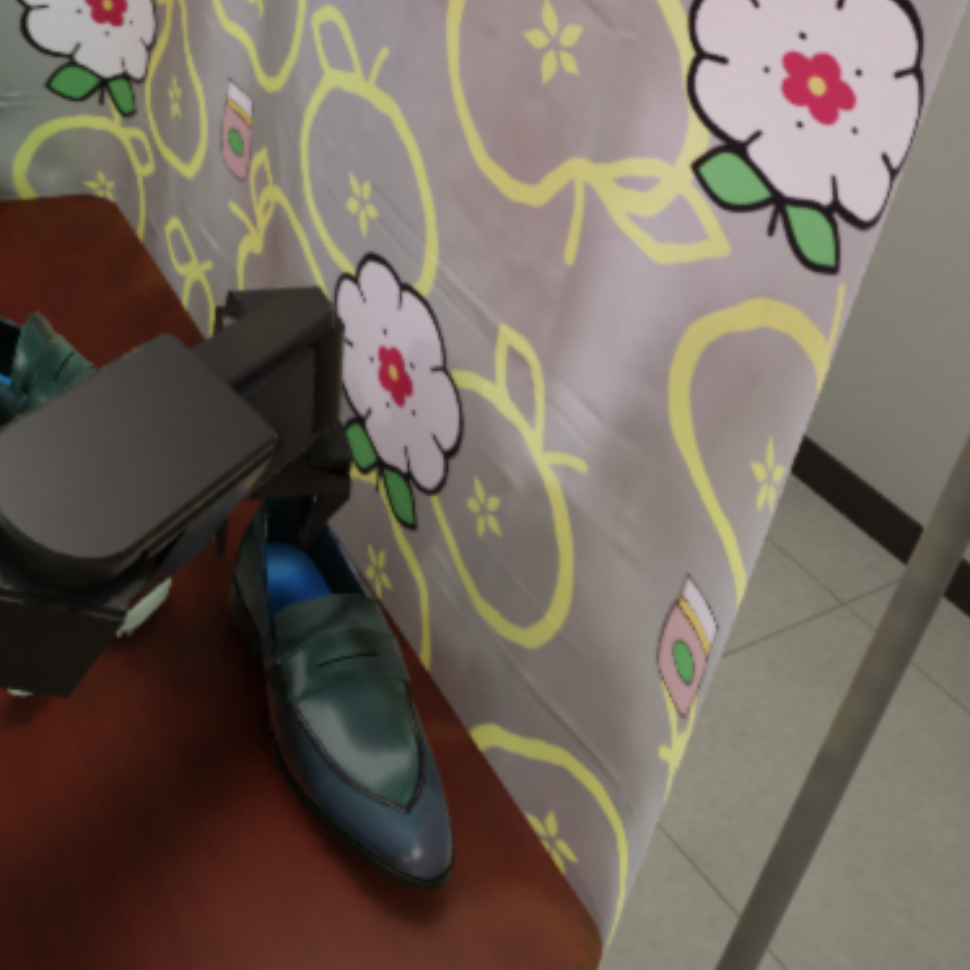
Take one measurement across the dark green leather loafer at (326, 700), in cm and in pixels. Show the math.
Actual size ≈ 10.0 cm
Edges: (269, 718), (409, 675)
Size in pixels = √((409 - 269)² + (718 - 675)²) = 146 px
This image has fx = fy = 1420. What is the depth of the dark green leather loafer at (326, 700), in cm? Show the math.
Distance = focal length · actual size / size in pixels = 1420 · 10.0 / 146 = 97.3 cm
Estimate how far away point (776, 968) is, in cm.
174.2
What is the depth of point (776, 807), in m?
1.96
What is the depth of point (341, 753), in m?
0.93
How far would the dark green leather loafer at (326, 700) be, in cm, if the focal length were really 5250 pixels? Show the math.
Distance = focal length · actual size / size in pixels = 5250 · 10.0 / 146 = 359.6 cm
